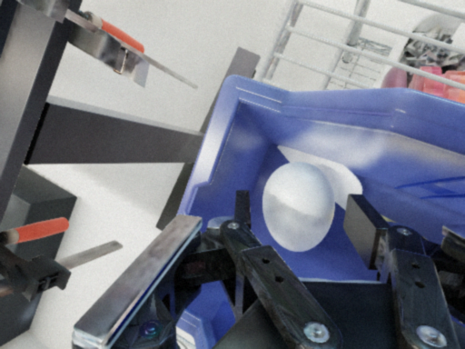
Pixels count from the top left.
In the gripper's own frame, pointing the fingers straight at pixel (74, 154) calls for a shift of 27.0 cm to the left and 4.5 cm down.
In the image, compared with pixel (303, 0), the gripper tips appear lower.
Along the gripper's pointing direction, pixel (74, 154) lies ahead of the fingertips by 24.6 cm.
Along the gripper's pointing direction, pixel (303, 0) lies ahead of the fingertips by 9.2 cm.
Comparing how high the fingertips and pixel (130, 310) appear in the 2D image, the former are higher.
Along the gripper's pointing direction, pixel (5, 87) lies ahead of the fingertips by 9.3 cm.
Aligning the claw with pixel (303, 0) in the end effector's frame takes 1.2 cm to the right and 11.8 cm up.
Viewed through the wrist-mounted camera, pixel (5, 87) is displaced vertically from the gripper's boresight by 5.8 cm up.
